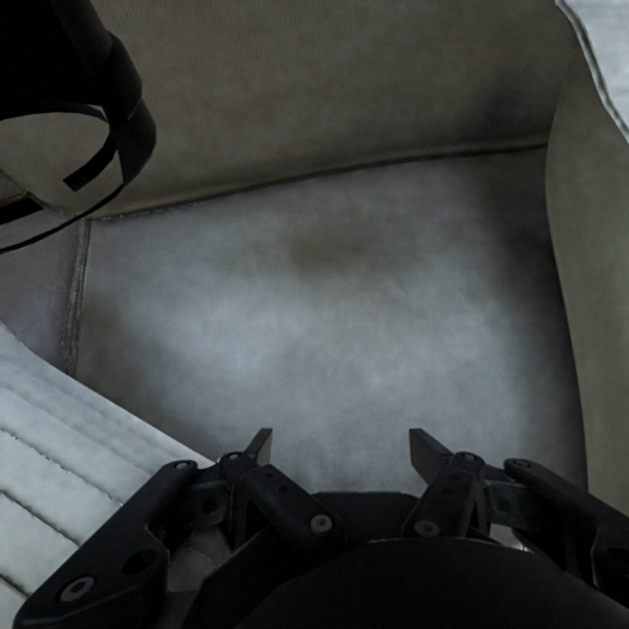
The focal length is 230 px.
How far is the spot at (143,41) from where the picture was taken? 14.1 cm
How far is the spot at (535,494) from where the picture was taken? 8.4 cm
How far is the spot at (499,491) from where the picture was taken? 8.7 cm
